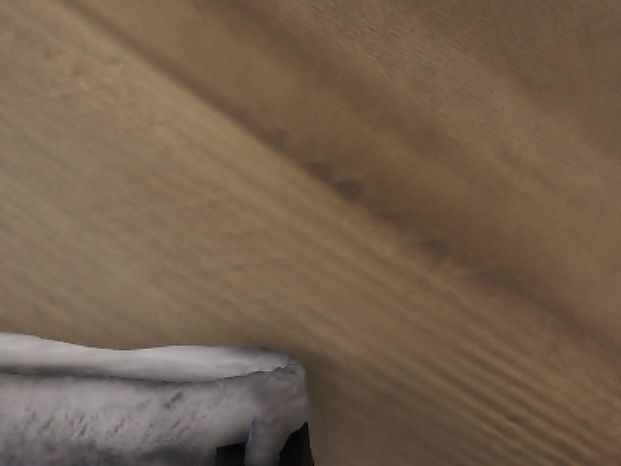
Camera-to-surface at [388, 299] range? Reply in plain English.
The depth is 20.3 cm.
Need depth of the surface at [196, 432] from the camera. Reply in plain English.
The camera is 17.9 cm from the surface at [196, 432].
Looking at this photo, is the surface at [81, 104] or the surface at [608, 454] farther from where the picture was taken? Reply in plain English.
The surface at [608, 454].
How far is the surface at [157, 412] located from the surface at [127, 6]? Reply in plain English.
~9.3 cm
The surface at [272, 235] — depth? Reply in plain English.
Roughly 19.5 cm.
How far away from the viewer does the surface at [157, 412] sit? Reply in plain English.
It's 18.0 cm away.
